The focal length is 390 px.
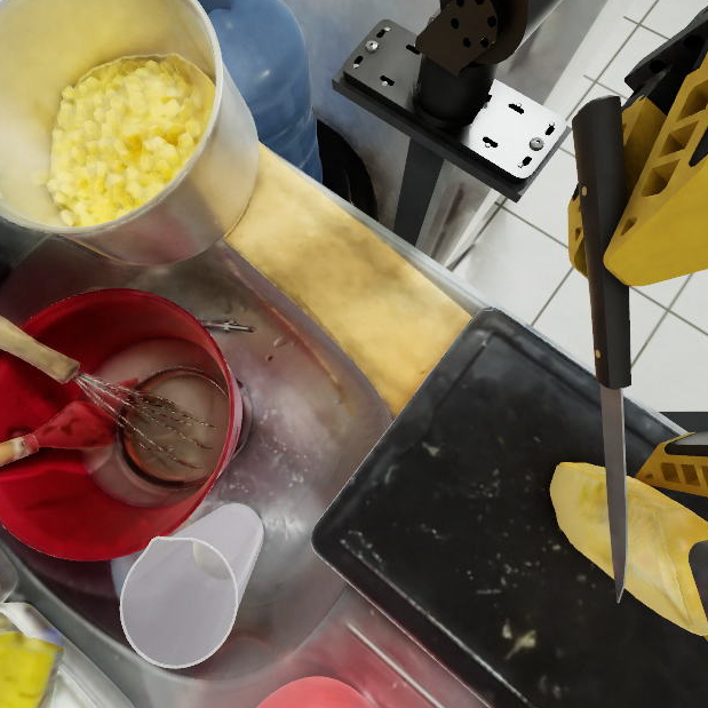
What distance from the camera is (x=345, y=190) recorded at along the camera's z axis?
3.248 ft

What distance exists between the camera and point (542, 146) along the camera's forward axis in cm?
33.8

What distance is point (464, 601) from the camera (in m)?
0.292

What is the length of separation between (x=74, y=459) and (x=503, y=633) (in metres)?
0.414

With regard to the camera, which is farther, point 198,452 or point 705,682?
point 198,452

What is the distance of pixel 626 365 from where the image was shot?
149mm

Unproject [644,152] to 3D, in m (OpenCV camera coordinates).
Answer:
(0.106, -0.074, 0.148)

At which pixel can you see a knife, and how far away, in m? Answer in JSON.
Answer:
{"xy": [609, 209], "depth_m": 0.135}

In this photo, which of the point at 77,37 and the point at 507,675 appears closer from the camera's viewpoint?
the point at 507,675

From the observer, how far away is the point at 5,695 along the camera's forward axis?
261 millimetres

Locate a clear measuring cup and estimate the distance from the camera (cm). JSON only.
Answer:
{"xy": [189, 607], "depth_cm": 33.7}

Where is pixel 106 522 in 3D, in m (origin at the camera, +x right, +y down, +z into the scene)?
(-0.224, 0.151, 0.344)

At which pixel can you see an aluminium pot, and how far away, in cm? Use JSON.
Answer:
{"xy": [22, 52], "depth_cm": 29.7}

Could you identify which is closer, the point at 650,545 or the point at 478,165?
the point at 650,545

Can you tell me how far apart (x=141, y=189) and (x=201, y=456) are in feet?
0.859

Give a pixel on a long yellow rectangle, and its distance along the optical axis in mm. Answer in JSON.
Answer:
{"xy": [319, 230], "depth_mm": 350}

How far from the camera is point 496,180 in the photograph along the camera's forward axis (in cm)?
34.6

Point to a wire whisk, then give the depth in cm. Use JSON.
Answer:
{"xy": [4, 332], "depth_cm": 29.4}

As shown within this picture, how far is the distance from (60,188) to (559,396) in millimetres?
473

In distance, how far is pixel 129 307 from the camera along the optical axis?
349mm

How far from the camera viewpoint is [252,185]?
34.4cm

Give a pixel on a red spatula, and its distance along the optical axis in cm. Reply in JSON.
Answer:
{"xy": [68, 431], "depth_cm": 34.9}

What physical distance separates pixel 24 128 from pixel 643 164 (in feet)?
1.484
